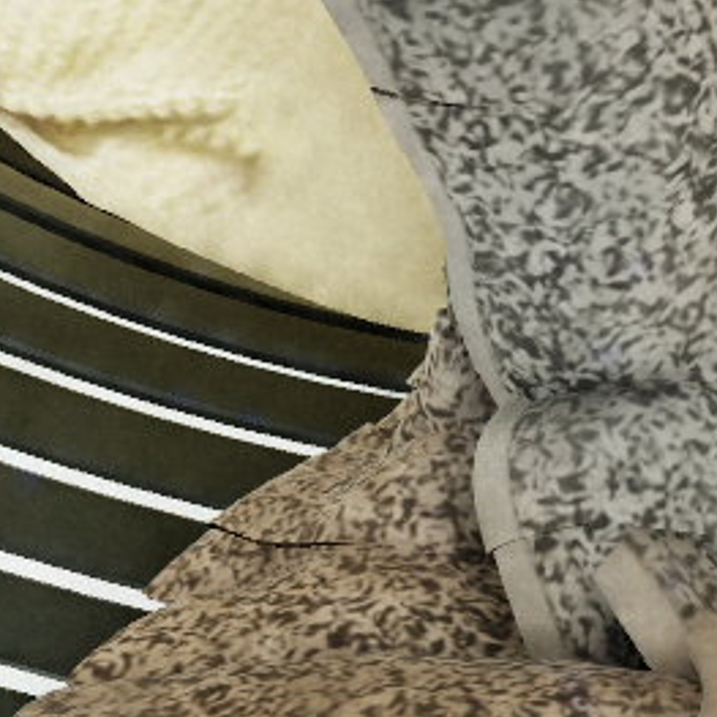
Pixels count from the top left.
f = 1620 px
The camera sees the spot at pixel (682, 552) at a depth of 27.6 cm.
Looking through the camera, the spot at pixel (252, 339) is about 40.6 cm away.
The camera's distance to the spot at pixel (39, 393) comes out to 37.2 cm.
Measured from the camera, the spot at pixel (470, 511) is 30.7 cm away.
